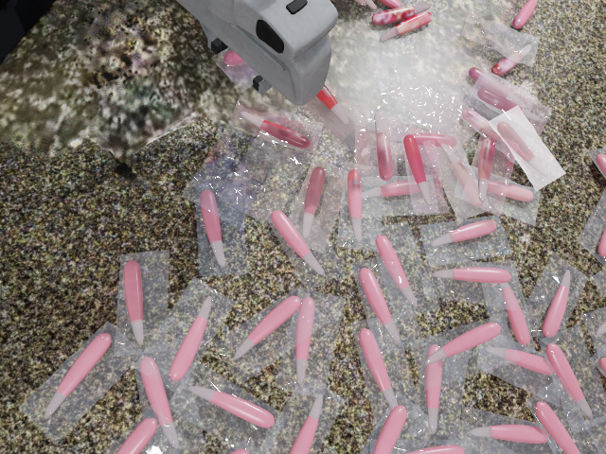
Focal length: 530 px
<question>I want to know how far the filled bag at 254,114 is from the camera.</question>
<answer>684 mm.</answer>
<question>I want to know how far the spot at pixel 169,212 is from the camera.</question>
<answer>640 mm.</answer>
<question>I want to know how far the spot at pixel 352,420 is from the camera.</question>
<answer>597 mm.</answer>
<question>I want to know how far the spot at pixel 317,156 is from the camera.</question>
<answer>702 mm.</answer>
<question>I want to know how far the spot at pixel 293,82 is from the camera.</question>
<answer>507 mm.</answer>
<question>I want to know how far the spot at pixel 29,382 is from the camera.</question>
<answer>551 mm.</answer>
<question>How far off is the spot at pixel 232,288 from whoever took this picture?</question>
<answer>623 mm.</answer>
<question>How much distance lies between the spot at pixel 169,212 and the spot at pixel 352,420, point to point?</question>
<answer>324 mm.</answer>
